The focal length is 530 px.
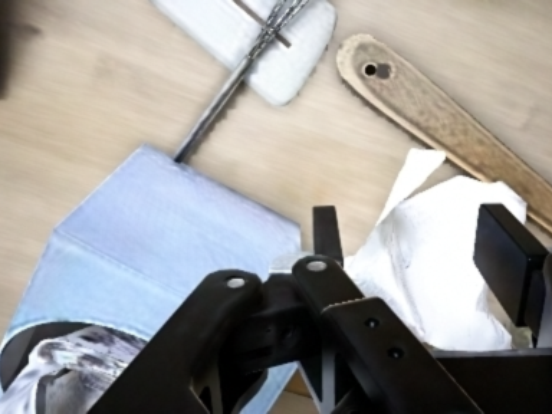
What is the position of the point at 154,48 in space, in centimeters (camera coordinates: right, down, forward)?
(-6.9, -9.1, 30.8)

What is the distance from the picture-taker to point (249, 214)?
0.31 m

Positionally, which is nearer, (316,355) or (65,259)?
(316,355)

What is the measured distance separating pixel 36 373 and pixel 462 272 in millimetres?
217

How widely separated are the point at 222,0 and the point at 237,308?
0.758 feet

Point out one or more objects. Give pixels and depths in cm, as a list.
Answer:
- thin metal utensil (223, 97): 30.6 cm
- white spatula (312, 30): 29.8 cm
- wooden spoon (437, 107): 30.3 cm

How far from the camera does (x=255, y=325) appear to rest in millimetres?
117

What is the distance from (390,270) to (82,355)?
0.14 metres

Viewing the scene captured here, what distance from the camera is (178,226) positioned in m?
0.25

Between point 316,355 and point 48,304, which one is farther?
point 48,304

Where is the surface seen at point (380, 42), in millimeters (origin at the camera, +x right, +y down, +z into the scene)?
(58, -92, 293)

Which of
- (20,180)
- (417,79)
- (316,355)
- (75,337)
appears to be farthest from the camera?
(20,180)

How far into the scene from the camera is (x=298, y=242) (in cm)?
30.5

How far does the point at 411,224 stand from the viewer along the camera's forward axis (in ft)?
1.03

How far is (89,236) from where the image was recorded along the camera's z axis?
0.676 ft

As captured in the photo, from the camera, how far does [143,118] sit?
0.32m

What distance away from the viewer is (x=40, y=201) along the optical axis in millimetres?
339

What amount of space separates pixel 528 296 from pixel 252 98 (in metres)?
0.22
